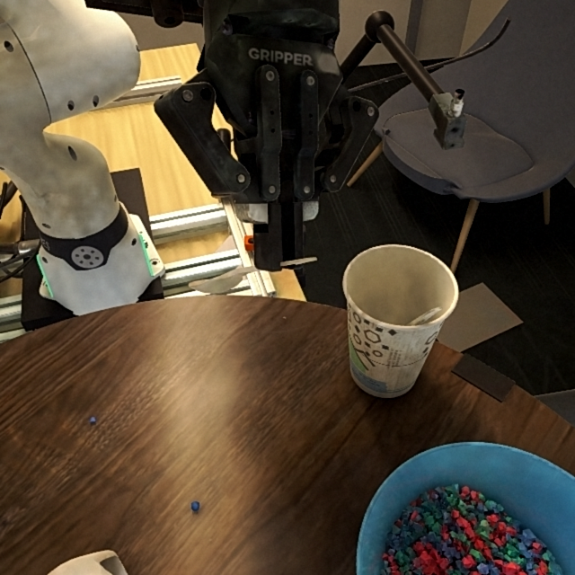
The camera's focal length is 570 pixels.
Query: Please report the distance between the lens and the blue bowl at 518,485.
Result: 15.7in.
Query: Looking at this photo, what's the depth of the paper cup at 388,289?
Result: 19.4in.
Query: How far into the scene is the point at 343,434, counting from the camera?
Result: 18.6in.
